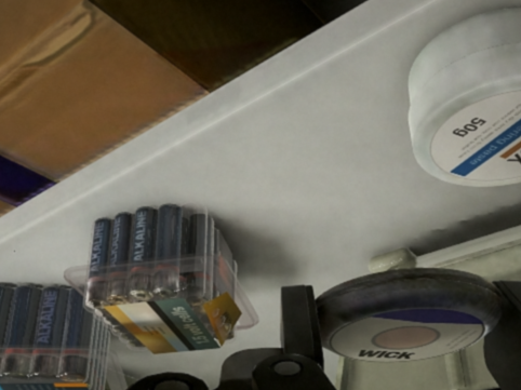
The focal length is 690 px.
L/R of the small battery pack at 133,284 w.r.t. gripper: Left
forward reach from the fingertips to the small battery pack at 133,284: 11.7 centimeters
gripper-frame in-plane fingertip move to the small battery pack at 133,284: 8.5 centimeters to the left, 3.9 centimeters down
